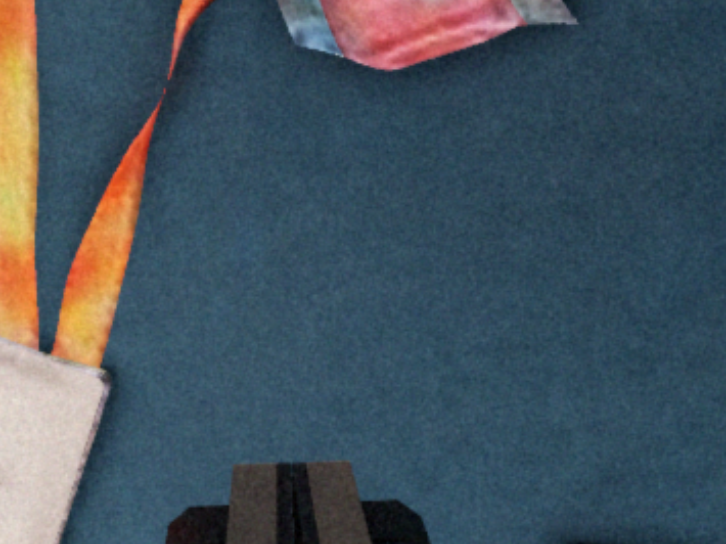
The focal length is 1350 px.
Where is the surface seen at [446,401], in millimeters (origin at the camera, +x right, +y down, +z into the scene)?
(25, 39, 414)

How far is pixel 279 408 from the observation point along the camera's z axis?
421mm

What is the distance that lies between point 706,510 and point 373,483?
0.328 ft

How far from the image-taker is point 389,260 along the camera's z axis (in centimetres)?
39.8

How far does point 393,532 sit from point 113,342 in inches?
11.26

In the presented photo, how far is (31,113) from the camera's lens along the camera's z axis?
0.39 m

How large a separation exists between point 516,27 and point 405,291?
8.4 cm

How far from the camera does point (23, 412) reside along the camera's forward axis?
0.42 m

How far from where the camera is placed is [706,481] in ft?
1.36

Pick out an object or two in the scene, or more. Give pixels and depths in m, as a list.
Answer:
- red wrapped candy packet (399, 7): 0.355 m
- white badge (13, 524): 0.442 m

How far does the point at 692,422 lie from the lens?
1.336 feet

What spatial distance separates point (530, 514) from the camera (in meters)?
0.42

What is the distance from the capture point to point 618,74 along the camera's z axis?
1.215 feet

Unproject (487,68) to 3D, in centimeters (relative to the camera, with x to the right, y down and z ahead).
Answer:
(3.4, -5.6, 37.3)
